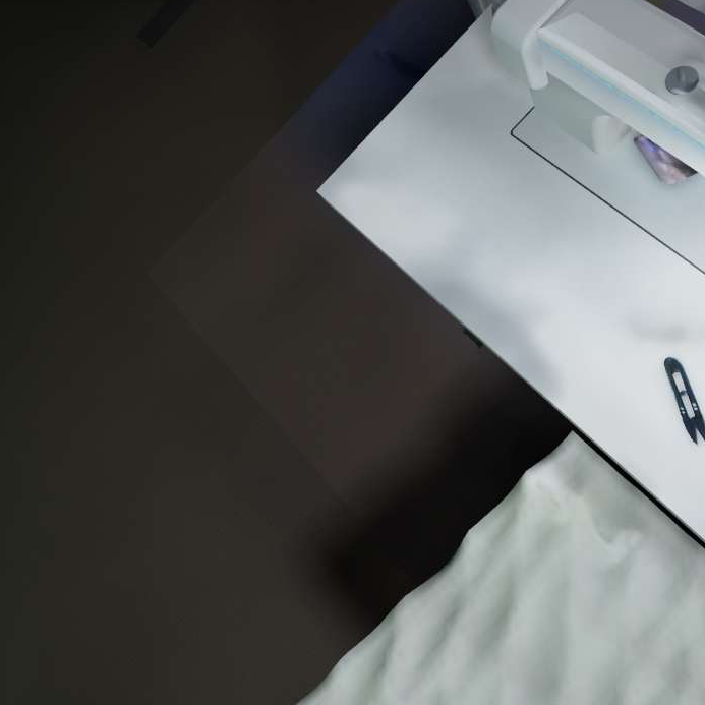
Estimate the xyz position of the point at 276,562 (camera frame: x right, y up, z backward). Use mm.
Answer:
(-186, -511, -1917)

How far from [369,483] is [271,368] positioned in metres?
0.420

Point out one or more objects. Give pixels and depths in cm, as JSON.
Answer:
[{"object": "black thread snips", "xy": [671, 364], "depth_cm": 98.3}]

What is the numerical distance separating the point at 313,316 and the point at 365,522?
556mm

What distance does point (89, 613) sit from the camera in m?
2.072

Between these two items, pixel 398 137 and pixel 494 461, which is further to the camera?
pixel 494 461

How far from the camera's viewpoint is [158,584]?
2.020m

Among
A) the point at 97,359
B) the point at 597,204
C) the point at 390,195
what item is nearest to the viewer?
the point at 597,204

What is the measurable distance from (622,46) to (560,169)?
0.240 metres

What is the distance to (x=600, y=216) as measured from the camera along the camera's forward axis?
1078mm

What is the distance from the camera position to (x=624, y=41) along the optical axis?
0.897 meters

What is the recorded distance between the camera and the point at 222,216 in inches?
89.76

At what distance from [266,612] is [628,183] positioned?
132.0 cm

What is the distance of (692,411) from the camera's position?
963 mm

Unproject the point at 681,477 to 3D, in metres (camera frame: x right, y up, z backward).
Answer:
(0.398, -0.152, -0.947)

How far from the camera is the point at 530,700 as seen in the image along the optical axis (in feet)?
3.296

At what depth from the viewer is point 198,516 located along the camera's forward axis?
203.2 centimetres
